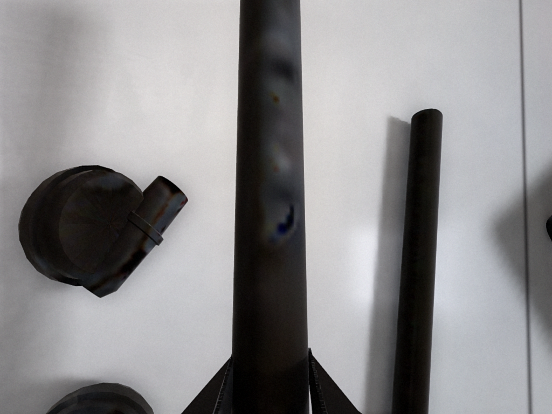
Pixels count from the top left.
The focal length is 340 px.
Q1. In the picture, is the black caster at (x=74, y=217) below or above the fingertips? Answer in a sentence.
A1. The black caster at (x=74, y=217) appears above the fingertips in the picture.

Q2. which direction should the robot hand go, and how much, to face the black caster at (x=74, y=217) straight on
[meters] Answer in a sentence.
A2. The offset is 0.063 m to the left and 0.032 m up.

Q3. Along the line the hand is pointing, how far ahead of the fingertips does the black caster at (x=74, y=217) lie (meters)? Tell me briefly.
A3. 0.025 m along the approach axis.

